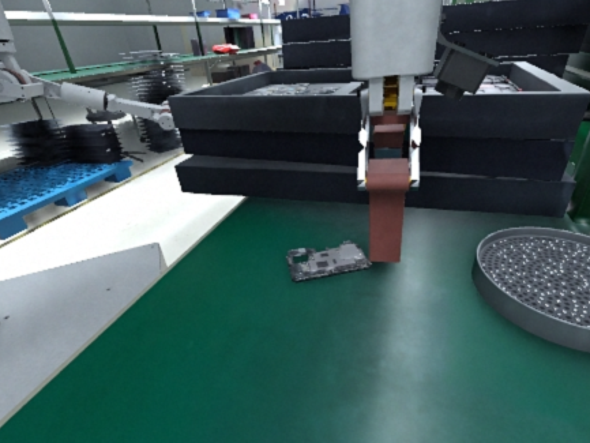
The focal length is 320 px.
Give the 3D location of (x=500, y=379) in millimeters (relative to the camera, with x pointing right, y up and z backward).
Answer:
(115, -88, -173)

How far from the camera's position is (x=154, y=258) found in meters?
0.952

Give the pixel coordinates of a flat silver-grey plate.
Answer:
[319,263]

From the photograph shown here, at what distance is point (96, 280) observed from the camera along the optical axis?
0.882m

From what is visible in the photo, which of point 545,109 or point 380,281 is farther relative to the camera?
point 545,109

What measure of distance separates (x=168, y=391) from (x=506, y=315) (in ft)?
0.711

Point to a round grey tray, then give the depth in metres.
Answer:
(586,314), 0.193 metres

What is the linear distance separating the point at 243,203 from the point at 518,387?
31.4 centimetres

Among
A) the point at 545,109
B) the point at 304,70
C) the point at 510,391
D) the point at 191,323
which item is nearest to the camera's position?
the point at 510,391

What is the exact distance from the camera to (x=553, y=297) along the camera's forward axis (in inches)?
8.14

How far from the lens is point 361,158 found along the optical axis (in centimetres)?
17.4

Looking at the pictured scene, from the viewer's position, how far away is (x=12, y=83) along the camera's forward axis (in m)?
0.760

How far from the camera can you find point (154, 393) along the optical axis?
0.607ft

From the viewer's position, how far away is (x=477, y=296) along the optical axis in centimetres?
23.0

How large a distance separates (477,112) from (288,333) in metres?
0.257

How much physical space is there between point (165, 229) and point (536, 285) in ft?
6.370

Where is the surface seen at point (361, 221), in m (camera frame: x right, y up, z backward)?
(0.070, -0.001, -0.338)

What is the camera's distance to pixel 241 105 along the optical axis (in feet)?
1.253

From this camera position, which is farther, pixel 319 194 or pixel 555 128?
pixel 319 194
